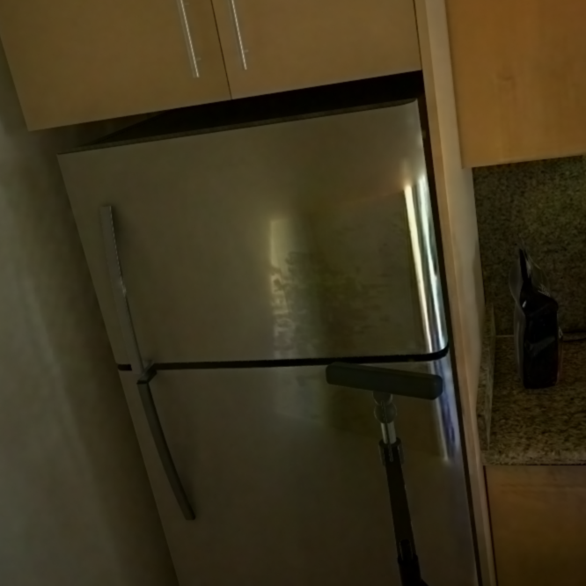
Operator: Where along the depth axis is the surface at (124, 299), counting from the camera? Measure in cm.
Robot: ~160 centimetres
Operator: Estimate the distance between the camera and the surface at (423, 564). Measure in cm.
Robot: ~170 centimetres
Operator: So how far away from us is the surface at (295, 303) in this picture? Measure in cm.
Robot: ~154 centimetres
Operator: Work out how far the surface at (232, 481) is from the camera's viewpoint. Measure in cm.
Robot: ~176 centimetres
